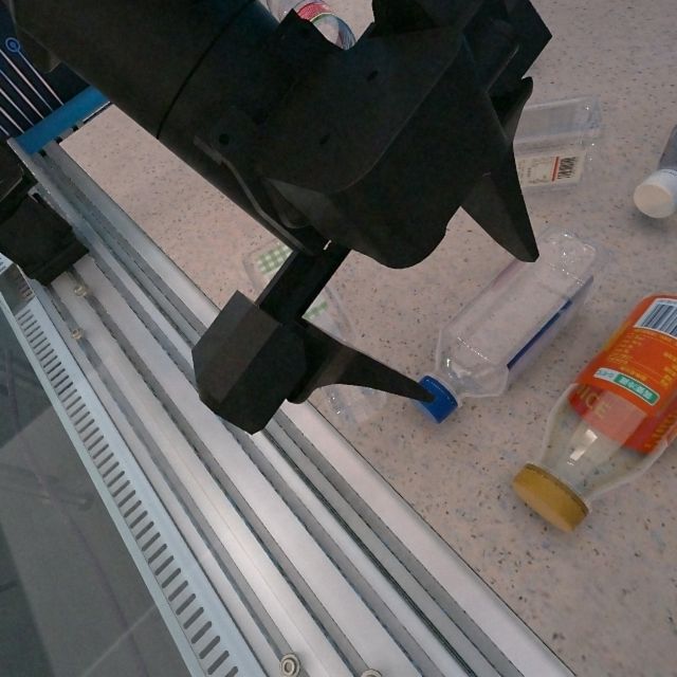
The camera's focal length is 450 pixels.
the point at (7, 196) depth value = 44.1 centimetres
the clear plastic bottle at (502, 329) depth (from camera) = 28.3 centimetres
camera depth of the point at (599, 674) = 23.5 centimetres
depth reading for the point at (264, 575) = 29.8 centimetres
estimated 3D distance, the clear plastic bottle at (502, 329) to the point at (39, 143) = 77.7 centimetres
